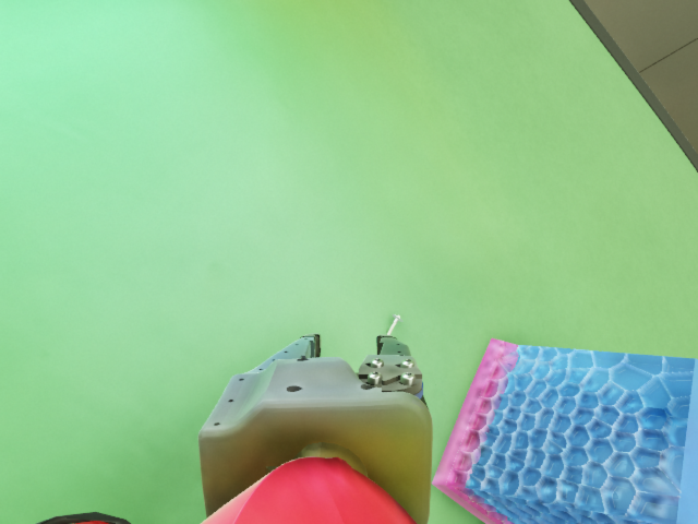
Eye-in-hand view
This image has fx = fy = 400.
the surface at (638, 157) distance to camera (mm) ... 541
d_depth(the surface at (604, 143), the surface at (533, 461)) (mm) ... 257
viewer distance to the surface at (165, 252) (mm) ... 237
